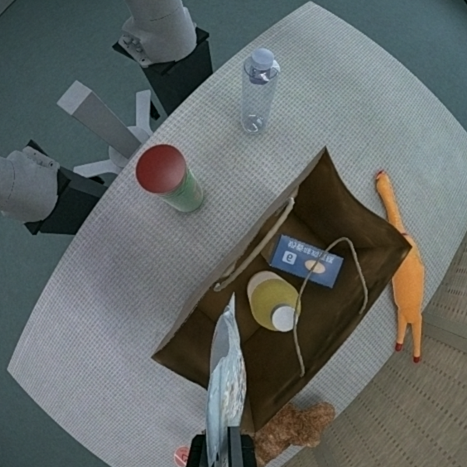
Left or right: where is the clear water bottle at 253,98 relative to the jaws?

Right.

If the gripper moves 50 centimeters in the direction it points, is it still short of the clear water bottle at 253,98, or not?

No.

